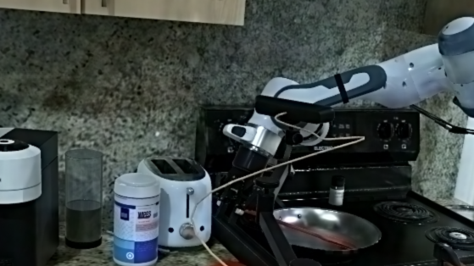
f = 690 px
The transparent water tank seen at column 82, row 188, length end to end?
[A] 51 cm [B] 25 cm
B
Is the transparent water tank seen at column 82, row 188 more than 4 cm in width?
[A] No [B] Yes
B
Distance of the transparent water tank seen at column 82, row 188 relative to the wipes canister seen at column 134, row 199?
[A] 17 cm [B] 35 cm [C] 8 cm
A
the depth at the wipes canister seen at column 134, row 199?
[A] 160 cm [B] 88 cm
A
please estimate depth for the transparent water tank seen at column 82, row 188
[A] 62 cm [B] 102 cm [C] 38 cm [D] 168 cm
D
